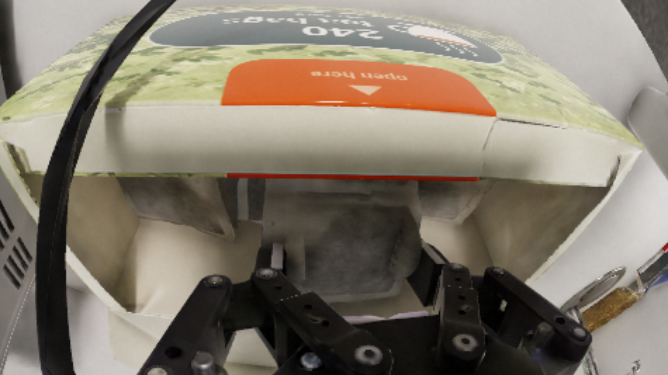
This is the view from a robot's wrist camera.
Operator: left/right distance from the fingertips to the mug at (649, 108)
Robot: Right by 30.5 centimeters
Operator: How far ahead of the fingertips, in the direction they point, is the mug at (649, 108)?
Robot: 0.6 centimeters
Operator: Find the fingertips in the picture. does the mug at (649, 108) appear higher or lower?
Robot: Higher
